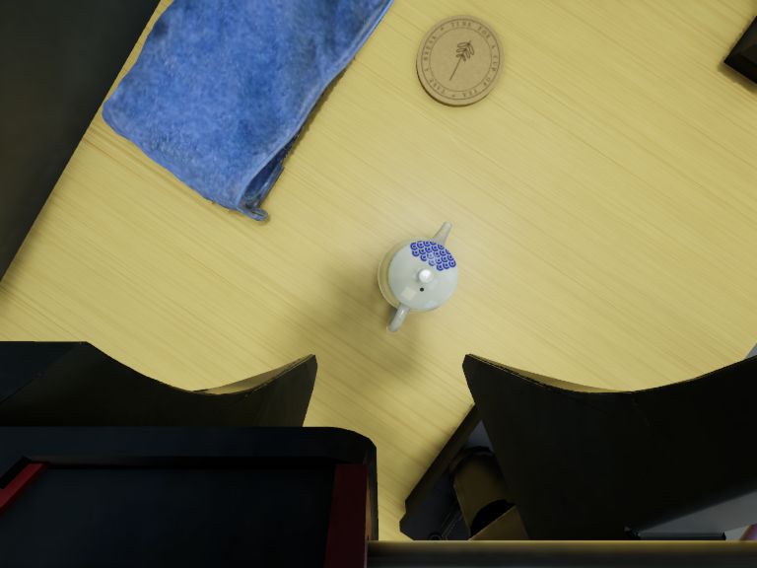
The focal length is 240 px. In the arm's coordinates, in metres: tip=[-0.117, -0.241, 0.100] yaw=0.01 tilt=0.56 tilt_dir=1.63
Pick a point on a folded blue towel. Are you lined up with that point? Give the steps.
Folded blue towel: pixel (186, 105)
Going straight down, the gripper lands at: (388, 310)
Gap right in the picture ≈ -0.207 m
Gap up in the picture ≈ 0.217 m
Picture right, in the arm's axes = (cos(yaw), sin(yaw)) = (cos(0.01), sin(0.01)) = (1.000, 0.010)
Picture up, in the arm's axes = (-sin(yaw), cos(yaw)) = (-0.010, 1.000)
Move = gap right × picture right + gap up × picture up = -0.207 × (1.000, 0.010) + 0.217 × (-0.010, 1.000) = (-0.209, 0.215) m
New position = tip + move = (-0.117, -0.241) + (-0.209, 0.215) = (-0.326, -0.026) m
Length of the move = √((-0.209)² + 0.215²) = 0.300 m
Lined up (within 0.02 m)? 0.300 ≥ 0.02, so no
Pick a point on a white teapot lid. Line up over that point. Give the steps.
White teapot lid: pixel (427, 277)
Going straight down, the gripper lands at: (388, 310)
Gap right in the picture ≈ 0.031 m
Gap up in the picture ≈ 0.041 m
Picture right, in the arm's axes = (cos(yaw), sin(yaw)) = (cos(0.01), sin(0.01)) = (1.000, 0.010)
Picture up, in the arm's axes = (-sin(yaw), cos(yaw)) = (-0.010, 1.000)
Move = gap right × picture right + gap up × picture up = 0.031 × (1.000, 0.010) + 0.041 × (-0.010, 1.000) = (0.031, 0.041) m
New position = tip + move = (-0.117, -0.241) + (0.031, 0.041) = (-0.086, -0.200) m
Length of the move = √(0.031² + 0.041²) = 0.051 m
Lined up before the move (within 0.02 m)? 0.051 ≥ 0.02, so no
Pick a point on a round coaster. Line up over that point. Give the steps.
Round coaster: pixel (453, 55)
Going straight down, the gripper lands at: (388, 310)
Gap right in the picture ≈ 0.073 m
Gap up in the picture ≈ 0.287 m
Picture right, in the arm's axes = (cos(yaw), sin(yaw)) = (cos(0.01), sin(0.01)) = (1.000, 0.010)
Picture up, in the arm's axes = (-sin(yaw), cos(yaw)) = (-0.010, 1.000)
Move = gap right × picture right + gap up × picture up = 0.073 × (1.000, 0.010) + 0.287 × (-0.010, 1.000) = (0.070, 0.288) m
New position = tip + move = (-0.117, -0.241) + (0.070, 0.288) = (-0.047, 0.047) m
Length of the move = √(0.070² + 0.288²) = 0.296 m
Lined up before the move (within 0.02 m)? 0.296 ≥ 0.02, so no
